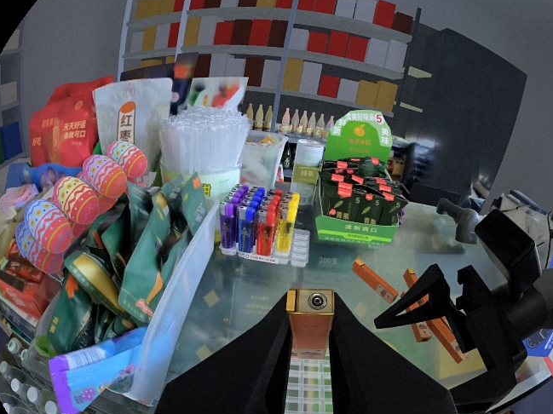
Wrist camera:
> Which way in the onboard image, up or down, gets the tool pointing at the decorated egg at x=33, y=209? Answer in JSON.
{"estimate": "up"}
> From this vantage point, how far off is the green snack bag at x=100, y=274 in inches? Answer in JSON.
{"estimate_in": 5.9}
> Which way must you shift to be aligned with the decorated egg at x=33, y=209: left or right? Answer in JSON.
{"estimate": "left"}
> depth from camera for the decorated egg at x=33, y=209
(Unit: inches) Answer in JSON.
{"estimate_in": 5.0}
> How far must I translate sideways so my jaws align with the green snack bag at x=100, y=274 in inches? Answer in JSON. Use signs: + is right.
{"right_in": -6.9}
